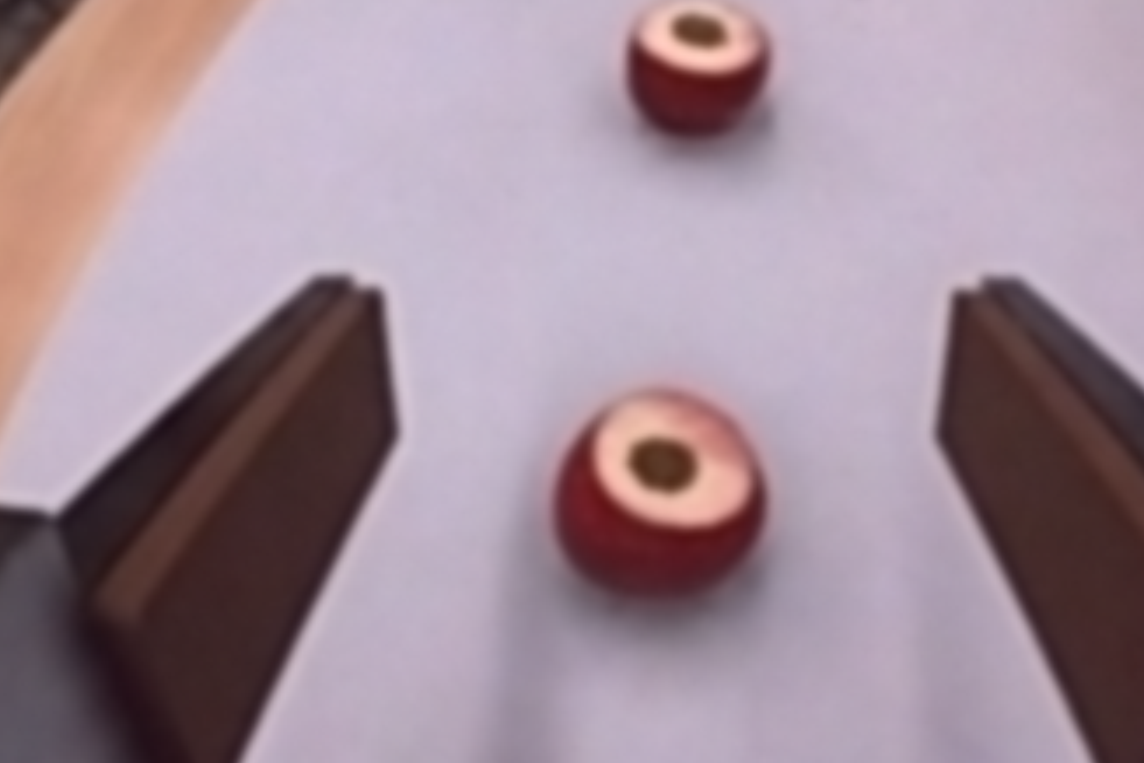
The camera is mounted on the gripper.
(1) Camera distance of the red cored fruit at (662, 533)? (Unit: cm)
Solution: The depth of the red cored fruit at (662, 533) is 11.9cm.
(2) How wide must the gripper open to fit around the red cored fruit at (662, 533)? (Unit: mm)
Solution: Side to side, the width of the red cored fruit at (662, 533) is about 28mm.
